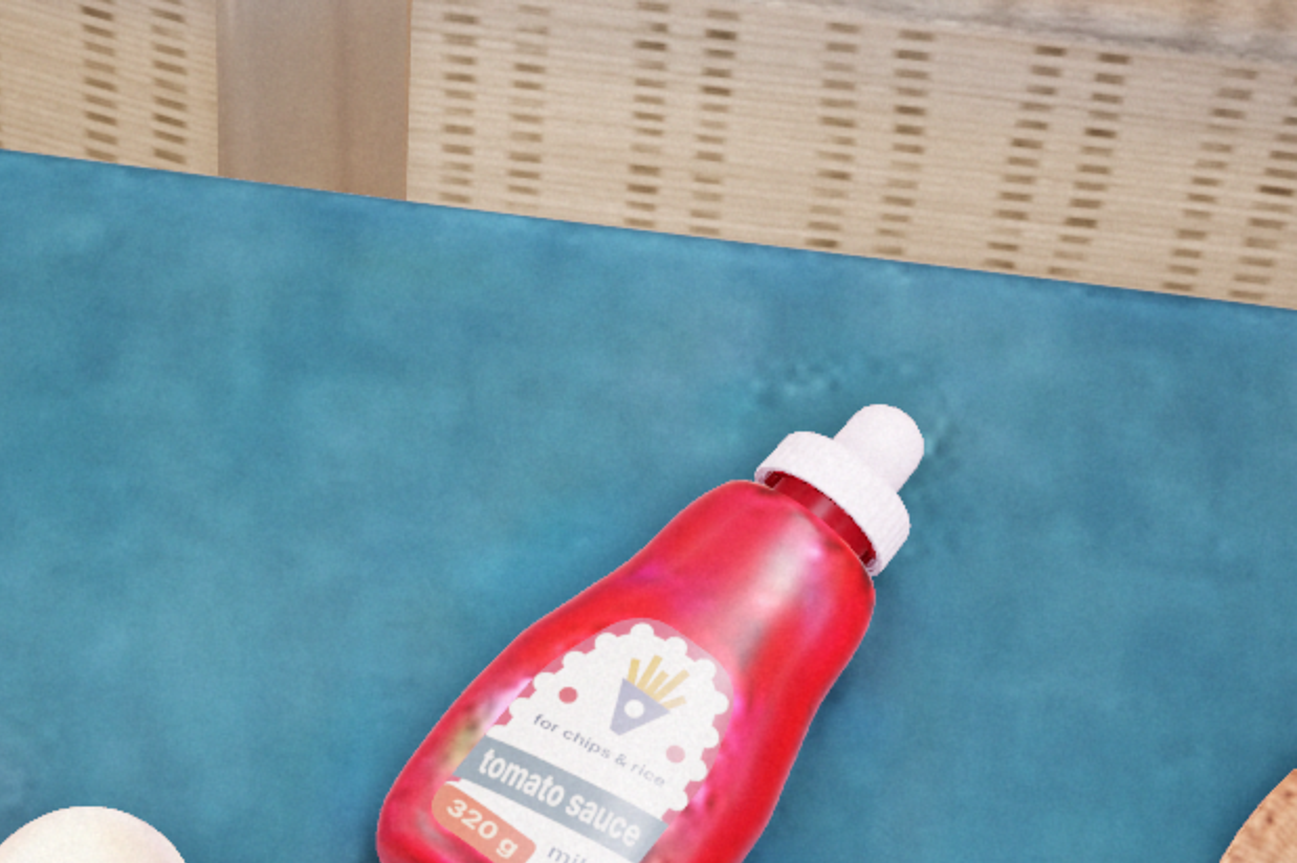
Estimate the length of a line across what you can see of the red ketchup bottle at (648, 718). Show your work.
Actual size ≈ 7.6 cm
Opposite edges: (532, 626), (771, 817)
Size in the image = √((771 − 532)² + (817 − 626)²) = 306 px
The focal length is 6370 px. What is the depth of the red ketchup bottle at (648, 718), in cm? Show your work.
Depth = focal length × actual size / size in the image = 6370 × 7.6 / 306 = 158.2 cm
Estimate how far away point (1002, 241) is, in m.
2.238
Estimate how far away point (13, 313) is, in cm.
164.8
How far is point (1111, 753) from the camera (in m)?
1.603
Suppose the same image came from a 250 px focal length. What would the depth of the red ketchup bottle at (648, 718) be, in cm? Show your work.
Depth = focal length × actual size / size in the image = 250 × 7.6 / 306 = 6.2 cm
